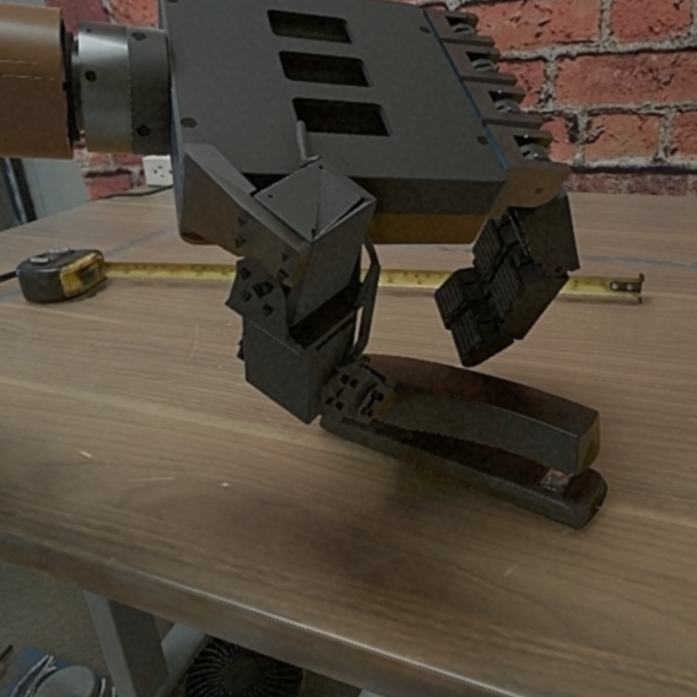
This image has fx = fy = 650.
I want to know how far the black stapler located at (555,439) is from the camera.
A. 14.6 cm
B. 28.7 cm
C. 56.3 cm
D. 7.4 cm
B
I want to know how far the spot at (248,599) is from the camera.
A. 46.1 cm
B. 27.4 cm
B
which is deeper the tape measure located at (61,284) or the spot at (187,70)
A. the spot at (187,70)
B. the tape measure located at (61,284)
B
